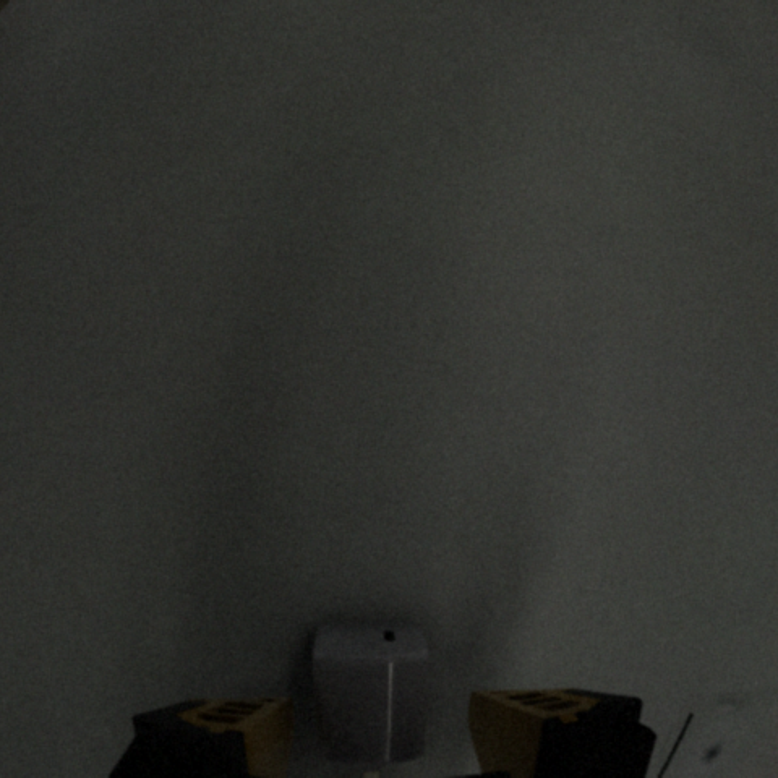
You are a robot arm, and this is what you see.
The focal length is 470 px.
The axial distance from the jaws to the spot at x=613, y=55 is 0.020 metres.
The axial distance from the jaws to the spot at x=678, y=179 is 0.020 metres.
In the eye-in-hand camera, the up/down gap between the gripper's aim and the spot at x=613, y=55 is 0.308 metres up.
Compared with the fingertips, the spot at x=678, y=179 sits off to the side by 0.153 metres to the right.
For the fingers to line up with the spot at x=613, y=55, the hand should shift 0.139 metres to the right.
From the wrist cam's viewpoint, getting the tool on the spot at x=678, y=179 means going up.
